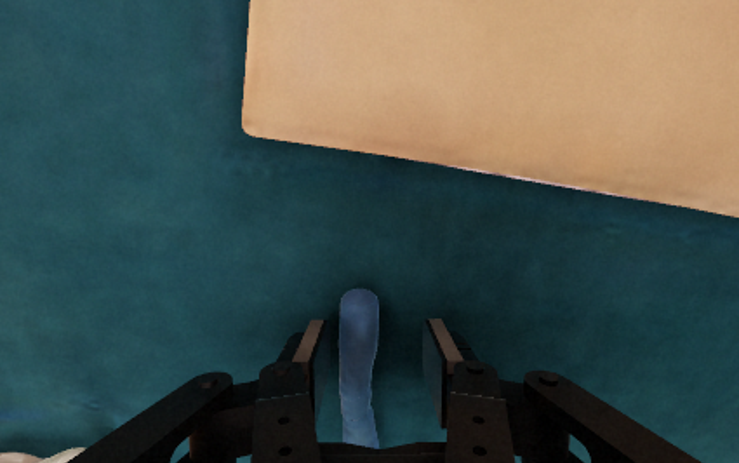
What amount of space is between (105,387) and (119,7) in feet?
0.535

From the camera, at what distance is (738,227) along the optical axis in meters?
0.150

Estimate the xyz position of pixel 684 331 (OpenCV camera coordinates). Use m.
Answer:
(0.140, 0.044, 0.170)

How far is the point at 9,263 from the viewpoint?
0.154m

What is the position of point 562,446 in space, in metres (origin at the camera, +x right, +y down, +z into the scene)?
(0.050, 0.055, 0.100)

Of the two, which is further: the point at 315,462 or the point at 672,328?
the point at 672,328

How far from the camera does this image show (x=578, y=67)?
0.121 m

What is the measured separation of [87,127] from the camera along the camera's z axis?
0.133m

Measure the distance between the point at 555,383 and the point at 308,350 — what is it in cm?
7.2

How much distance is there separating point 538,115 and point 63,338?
21.5 cm

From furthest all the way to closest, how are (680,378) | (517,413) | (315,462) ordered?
(680,378) > (517,413) > (315,462)

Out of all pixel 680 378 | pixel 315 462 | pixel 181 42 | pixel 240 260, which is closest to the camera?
pixel 315 462

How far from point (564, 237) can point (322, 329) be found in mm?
101

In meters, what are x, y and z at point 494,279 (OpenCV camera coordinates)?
(0.052, 0.019, 0.159)

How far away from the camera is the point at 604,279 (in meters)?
0.159

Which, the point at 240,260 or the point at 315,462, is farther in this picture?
the point at 240,260

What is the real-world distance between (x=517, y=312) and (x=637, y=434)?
8.4cm

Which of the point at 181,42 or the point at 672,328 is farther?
the point at 672,328

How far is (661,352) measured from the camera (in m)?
0.175

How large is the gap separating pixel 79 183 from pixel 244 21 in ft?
0.284

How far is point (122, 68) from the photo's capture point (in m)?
0.125

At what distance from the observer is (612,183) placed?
0.137 meters

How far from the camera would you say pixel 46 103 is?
129 mm
